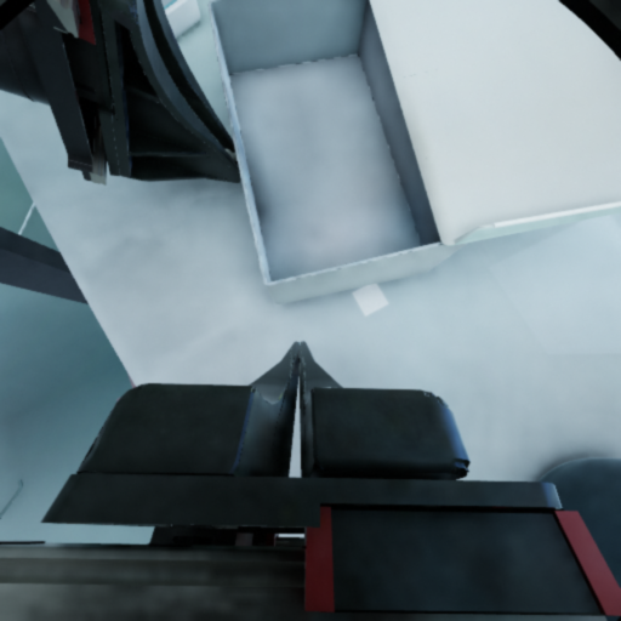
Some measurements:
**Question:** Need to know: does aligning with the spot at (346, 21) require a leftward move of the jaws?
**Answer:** No.

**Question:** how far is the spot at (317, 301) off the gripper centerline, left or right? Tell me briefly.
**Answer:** Best guess: 1.1 cm right.

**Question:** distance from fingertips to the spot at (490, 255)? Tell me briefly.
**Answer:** The spot at (490, 255) is 19.3 cm away.

